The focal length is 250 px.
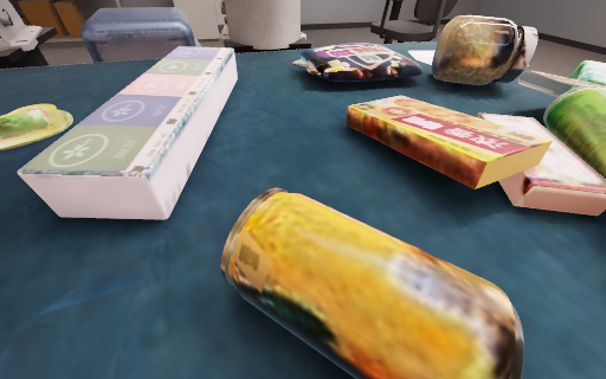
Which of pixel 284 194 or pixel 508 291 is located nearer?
pixel 284 194

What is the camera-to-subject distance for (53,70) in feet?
1.216

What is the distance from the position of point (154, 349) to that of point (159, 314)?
0.017 meters

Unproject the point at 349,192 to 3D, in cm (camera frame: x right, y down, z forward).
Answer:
(3.9, 0.2, 20.5)

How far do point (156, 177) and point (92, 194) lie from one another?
4.1cm

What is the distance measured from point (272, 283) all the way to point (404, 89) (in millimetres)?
372

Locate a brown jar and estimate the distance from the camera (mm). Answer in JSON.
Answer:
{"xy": [481, 59], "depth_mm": 344}

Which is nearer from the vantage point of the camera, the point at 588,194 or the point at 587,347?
the point at 587,347

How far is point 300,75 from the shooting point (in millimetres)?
399

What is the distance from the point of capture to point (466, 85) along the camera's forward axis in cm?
39.5

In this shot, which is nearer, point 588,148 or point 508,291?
point 508,291

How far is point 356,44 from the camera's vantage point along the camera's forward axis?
401mm

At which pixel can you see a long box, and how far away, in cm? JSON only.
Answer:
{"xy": [175, 103], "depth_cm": 21.8}

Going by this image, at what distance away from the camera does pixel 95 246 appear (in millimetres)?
159

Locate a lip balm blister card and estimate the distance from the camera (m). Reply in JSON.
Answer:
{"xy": [34, 129], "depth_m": 0.247}

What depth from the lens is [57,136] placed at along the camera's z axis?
246 millimetres

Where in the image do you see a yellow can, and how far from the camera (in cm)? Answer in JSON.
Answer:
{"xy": [411, 310], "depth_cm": 8.2}

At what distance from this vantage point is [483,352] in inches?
2.90

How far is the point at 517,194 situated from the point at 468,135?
61mm

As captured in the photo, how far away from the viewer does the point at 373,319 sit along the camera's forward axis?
83 mm

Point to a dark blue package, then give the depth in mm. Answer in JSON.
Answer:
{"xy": [371, 59], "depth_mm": 361}

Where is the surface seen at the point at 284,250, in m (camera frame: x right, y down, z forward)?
(-0.007, 0.024, 0.098)
